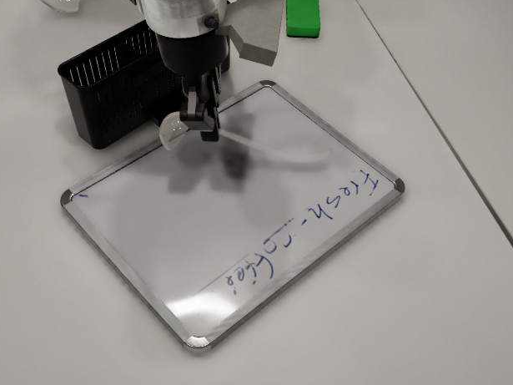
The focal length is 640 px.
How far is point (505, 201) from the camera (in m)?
0.86
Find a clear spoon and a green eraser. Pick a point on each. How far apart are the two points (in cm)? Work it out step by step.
Clear spoon: pixel (67, 7), depth ≈ 107.1 cm
Green eraser: pixel (302, 3), depth ≈ 108.7 cm
Gap across the image ≈ 39.1 cm
Depth gap = 108.7 - 107.1 = 1.6 cm
Straight-line distance = sqrt(gap across the image^2 + depth gap^2) = sqrt(39.1^2 + 1.6^2) = 39.1 cm
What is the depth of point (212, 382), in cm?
67.8
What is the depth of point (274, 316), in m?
0.73
